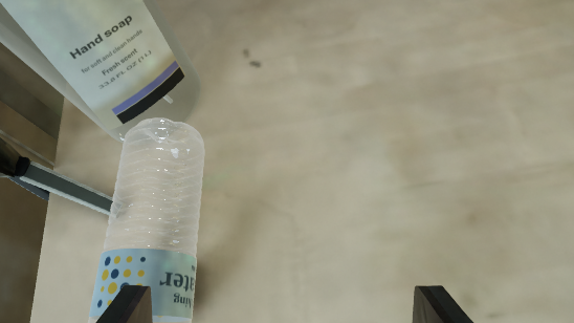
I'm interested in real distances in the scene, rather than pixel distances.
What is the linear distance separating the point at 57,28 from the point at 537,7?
365 mm

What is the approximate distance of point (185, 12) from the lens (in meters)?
0.401

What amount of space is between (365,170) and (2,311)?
0.721 metres

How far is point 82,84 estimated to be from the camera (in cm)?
25.3

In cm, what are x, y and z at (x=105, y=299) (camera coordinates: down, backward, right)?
(7.9, -23.0, -10.5)

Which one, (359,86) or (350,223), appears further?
(359,86)

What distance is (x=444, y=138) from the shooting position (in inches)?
12.02

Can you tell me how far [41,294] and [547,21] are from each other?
17.96 inches

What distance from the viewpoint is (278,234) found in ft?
0.963

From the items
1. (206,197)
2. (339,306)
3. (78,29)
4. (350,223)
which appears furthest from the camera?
(206,197)

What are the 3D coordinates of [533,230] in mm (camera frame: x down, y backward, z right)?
(45, -270, 162)

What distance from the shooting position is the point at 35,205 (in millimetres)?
808

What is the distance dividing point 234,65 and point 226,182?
115 millimetres

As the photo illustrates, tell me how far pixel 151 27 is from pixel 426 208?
0.224 meters

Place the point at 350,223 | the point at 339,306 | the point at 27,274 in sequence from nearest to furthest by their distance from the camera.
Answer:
the point at 339,306
the point at 350,223
the point at 27,274

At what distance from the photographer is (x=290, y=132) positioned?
32.7 centimetres

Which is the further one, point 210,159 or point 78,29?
point 210,159

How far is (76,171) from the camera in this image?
341 millimetres

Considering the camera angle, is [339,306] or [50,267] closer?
[339,306]

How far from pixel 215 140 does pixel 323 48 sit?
0.413 feet

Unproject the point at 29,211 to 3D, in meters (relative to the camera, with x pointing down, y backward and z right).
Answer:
(0.099, -0.791, -0.515)

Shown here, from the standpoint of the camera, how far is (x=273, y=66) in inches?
14.04

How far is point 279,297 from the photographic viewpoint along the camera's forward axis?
0.903ft
